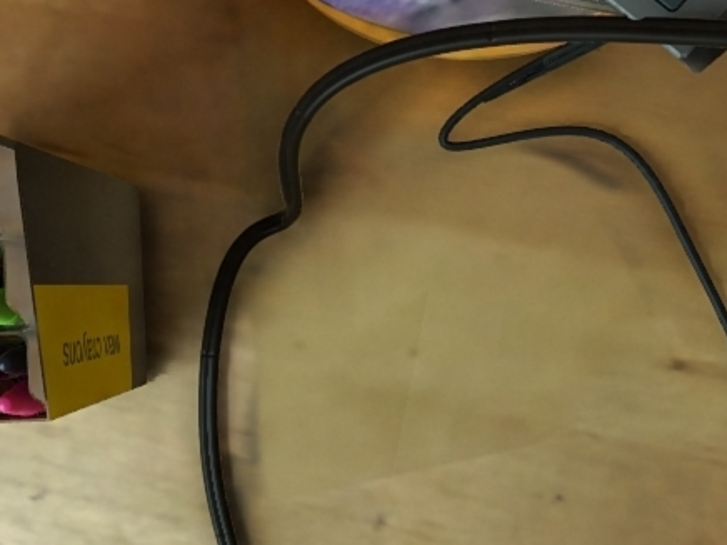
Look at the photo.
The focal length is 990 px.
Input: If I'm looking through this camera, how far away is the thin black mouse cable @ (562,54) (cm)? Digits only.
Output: 27.7
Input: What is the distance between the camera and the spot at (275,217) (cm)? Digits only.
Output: 28.6
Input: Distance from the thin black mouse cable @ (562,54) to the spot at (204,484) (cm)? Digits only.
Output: 15.9
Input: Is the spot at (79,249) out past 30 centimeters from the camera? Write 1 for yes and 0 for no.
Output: 0
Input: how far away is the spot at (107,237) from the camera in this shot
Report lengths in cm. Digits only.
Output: 25.8
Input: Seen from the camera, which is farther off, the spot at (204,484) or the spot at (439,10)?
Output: spot at (204,484)
